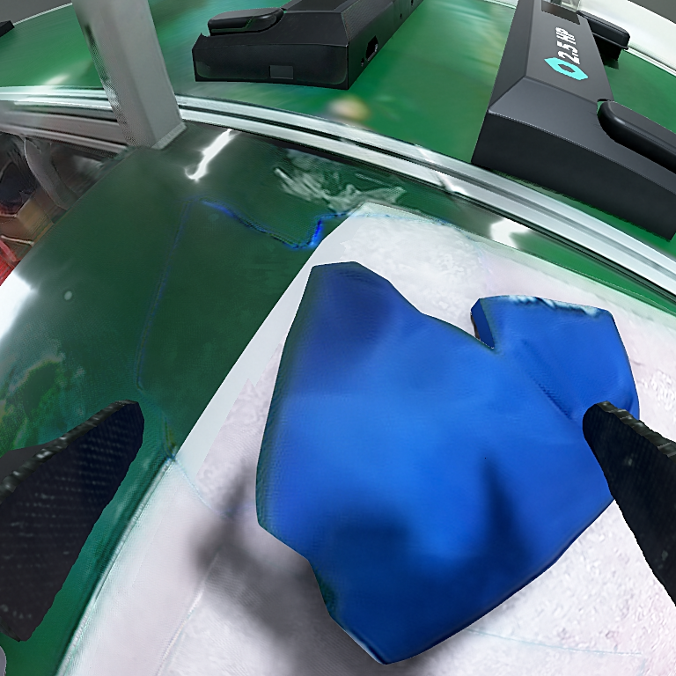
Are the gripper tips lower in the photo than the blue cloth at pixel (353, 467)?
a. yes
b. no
b. no
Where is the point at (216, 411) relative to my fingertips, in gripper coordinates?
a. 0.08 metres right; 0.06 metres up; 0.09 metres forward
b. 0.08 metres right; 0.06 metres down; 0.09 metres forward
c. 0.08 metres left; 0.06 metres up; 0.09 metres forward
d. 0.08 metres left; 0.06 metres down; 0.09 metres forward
d. 0.08 metres left; 0.06 metres down; 0.09 metres forward
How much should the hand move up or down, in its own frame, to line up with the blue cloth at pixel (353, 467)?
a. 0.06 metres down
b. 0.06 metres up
a. 0.06 metres down
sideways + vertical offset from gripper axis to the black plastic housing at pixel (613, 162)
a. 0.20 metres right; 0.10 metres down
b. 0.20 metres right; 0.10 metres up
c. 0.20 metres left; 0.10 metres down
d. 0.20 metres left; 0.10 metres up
b. 0.20 metres right; 0.10 metres up
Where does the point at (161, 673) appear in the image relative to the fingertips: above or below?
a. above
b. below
b. below
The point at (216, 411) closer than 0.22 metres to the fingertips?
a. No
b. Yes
b. Yes
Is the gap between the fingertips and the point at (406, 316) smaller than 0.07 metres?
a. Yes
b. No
b. No
